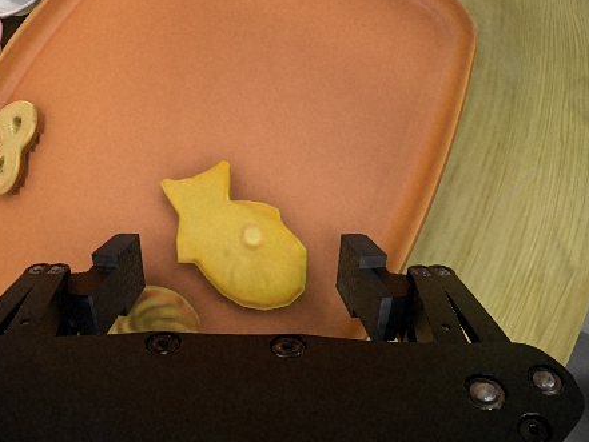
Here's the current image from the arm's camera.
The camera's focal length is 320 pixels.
The actual distance between the yellow fish-shaped cookie located at column 271, row 253 and the pretzel-shaped cookie located at column 16, row 134 is close to 5.0 inches.
The actual distance between pixel column 281, row 298 and pixel column 545, row 71 is close to 9.3 inches.
The actual distance between pixel column 418, row 172 and pixel column 266, row 330 is close to 3.5 inches.
The actual distance between pixel column 186, row 235 and pixel column 534, row 278 is close to 7.2 inches.
Seen from the camera, the pretzel-shaped cookie located at column 16, row 134 lies at a depth of 3.9 inches.
Pixel column 418, row 172 lies at roughly 4.9 inches from the camera.
Looking through the camera, the yellow fish-shaped cookie located at column 271, row 253 is about 4.2 inches away.
